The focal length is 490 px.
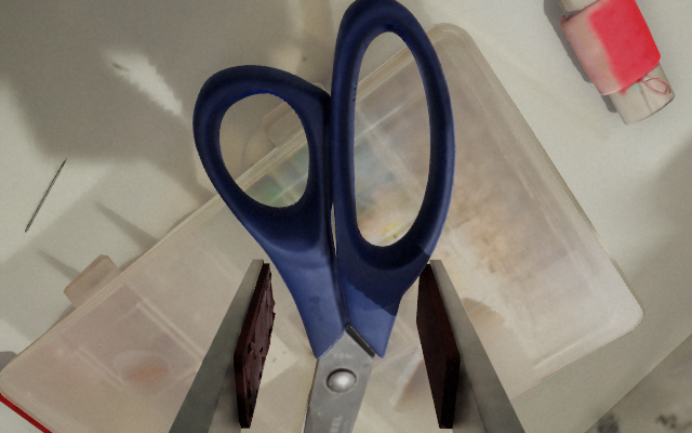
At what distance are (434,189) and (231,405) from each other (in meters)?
0.071

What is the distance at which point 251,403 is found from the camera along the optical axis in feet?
0.380

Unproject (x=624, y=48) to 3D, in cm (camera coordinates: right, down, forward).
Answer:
(8.8, -5.3, 15.6)

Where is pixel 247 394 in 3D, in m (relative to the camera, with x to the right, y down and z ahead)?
(-0.023, 0.041, 0.113)

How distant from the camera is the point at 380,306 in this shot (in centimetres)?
14.3

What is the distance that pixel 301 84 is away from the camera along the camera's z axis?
11.7 cm

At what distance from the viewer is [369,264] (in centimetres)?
13.7

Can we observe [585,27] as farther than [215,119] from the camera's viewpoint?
Yes

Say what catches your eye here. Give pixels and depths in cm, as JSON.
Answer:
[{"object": "blue handled scissors", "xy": [338, 318], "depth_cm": 14.4}, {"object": "pink thread spool", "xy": [613, 34], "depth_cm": 15.4}]

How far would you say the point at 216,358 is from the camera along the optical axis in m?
0.105

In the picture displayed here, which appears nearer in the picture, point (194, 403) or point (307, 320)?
point (194, 403)

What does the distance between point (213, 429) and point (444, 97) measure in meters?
0.086

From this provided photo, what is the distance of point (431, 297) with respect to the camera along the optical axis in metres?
0.129

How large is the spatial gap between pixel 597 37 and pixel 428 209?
8.2 cm

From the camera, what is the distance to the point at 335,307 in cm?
14.3

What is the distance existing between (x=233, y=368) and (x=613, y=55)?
14.7cm

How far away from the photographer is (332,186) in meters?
0.131

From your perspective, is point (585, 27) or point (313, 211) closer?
point (313, 211)
